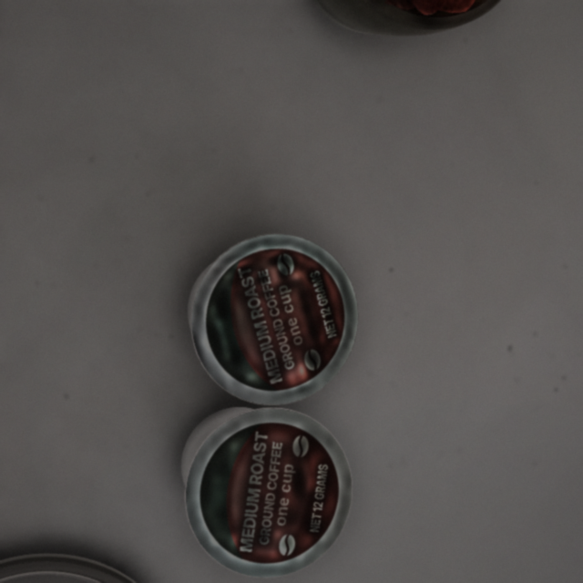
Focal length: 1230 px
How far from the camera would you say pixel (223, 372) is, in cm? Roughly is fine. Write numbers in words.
Thirty-five centimetres.
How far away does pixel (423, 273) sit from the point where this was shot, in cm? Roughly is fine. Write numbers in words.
Forty-one centimetres.
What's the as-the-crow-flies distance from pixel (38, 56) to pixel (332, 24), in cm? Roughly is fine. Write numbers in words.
Ten centimetres.
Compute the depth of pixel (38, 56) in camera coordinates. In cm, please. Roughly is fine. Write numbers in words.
Thirty-eight centimetres.
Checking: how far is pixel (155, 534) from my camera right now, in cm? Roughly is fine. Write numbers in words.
Forty centimetres.
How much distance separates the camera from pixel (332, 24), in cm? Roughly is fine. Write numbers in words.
Forty centimetres.
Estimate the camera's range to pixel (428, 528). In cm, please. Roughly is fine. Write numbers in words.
Forty-two centimetres.
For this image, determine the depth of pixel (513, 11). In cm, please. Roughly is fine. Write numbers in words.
Forty-two centimetres.
